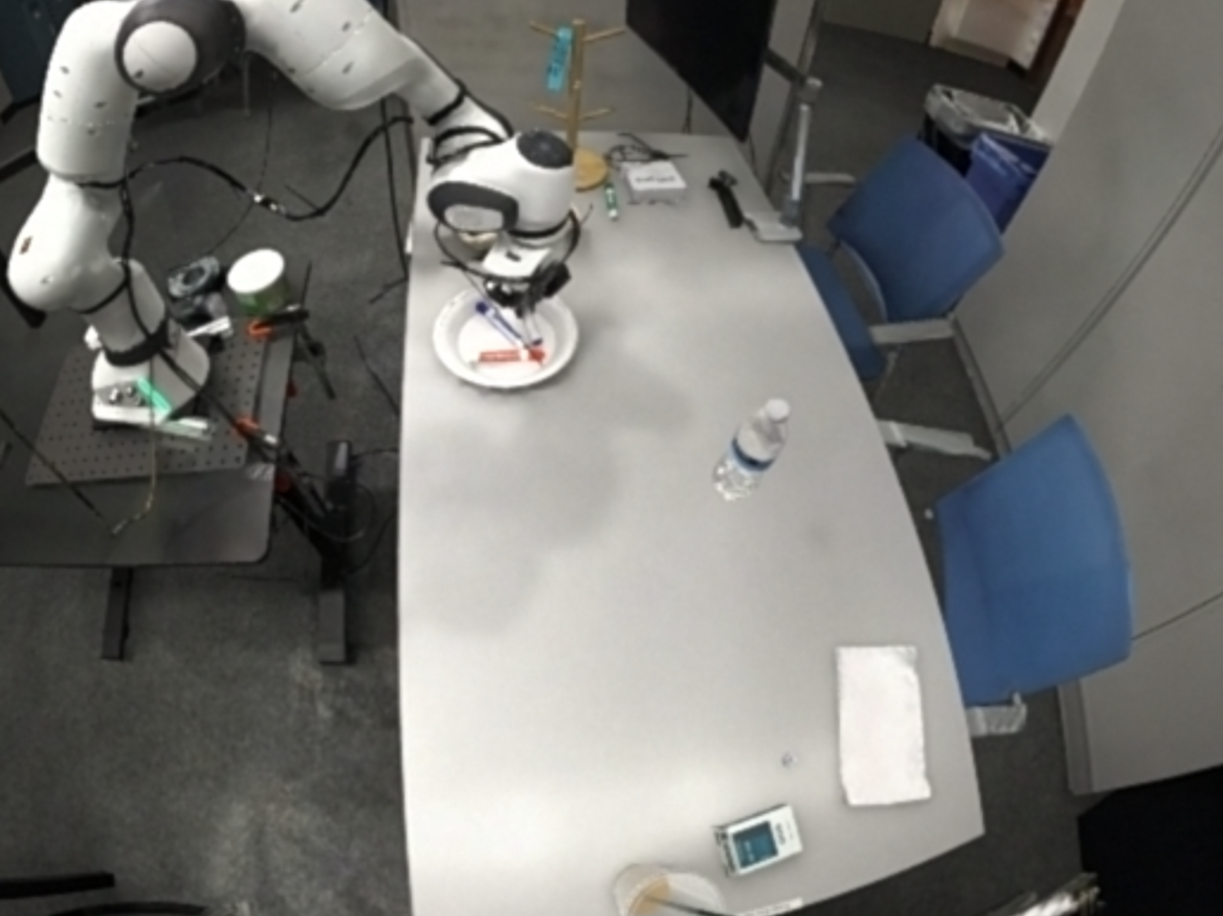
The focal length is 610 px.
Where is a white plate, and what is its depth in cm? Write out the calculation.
Pixel: (557, 322)
Endpoints: (435, 329), (575, 347)
Apparent size = √((575 − 435)² + (347 − 329)²) = 141 px
Physical size ≈ 22.2 cm
Depth = focal length × physical size ÷ apparent size = 610 × 22.2 ÷ 141 = 96.0 cm
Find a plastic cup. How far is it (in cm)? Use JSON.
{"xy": [662, 895], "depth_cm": 42.2}
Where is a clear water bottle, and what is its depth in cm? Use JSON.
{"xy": [741, 453], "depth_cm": 72.1}
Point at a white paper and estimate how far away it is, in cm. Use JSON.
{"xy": [874, 729], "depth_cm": 63.8}
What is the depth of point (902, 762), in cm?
61.0
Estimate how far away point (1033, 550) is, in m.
0.779
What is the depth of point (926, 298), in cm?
118.1
